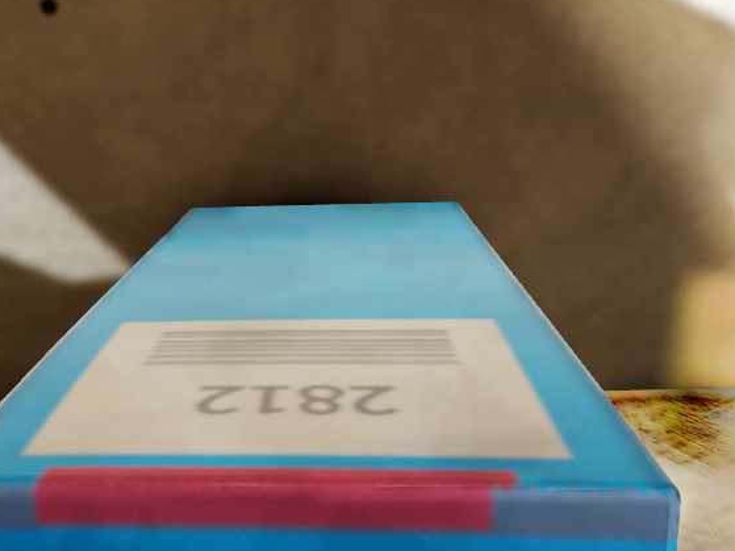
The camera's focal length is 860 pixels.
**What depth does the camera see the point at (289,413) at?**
about 8.3 centimeters

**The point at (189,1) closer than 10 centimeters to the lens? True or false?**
false

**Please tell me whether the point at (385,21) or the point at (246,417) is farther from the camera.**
the point at (385,21)

